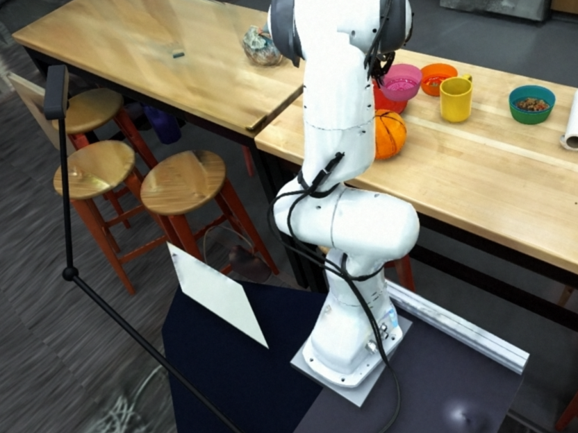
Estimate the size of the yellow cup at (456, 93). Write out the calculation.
Actual span ≈ 12.7 cm
Edge pixels: (456, 77), (456, 122)
Apparent span = 122 - 77 = 45 px
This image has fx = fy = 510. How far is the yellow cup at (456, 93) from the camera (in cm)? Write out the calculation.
Distance from the camera = focal length × actual span / apparent span = 510 × 12.7 / 45 = 143.9 cm
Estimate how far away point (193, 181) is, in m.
1.928
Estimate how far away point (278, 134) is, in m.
1.546
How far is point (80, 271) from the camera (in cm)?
251.7
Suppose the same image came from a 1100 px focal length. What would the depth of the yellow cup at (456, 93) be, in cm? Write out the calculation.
Distance from the camera = focal length × actual span / apparent span = 1100 × 12.7 / 45 = 310.4 cm
